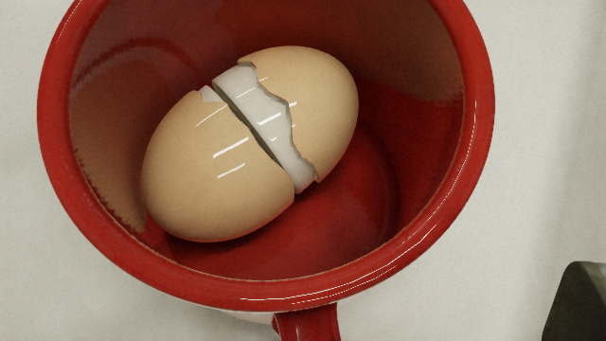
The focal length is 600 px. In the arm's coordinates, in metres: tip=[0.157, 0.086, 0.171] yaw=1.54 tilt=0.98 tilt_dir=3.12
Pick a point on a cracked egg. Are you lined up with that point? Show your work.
Cracked egg: pixel (220, 182)
Where the gripper would land, going straight down: (284, 314)
Gap right in the image ≈ -0.016 m
Gap up in the image ≈ 0.029 m
Image right, in the arm's axes = (cos(yaw), sin(yaw)) = (cos(1.54), sin(1.54)) = (0.031, 1.000)
Image up, in the arm's axes = (-sin(yaw), cos(yaw)) = (-1.000, 0.031)
Move = gap right × image right + gap up × image up = -0.016 × (0.031, 1.000) + 0.029 × (-1.000, 0.031) = (-0.029, -0.015) m
Target = tip + move = (0.157, 0.086) + (-0.029, -0.015) = (0.128, 0.071) m
Distance to move = √((-0.029)² + (-0.015)²) = 0.033 m
Lined up (within 0.02 m)? 0.033 ≥ 0.02, so no
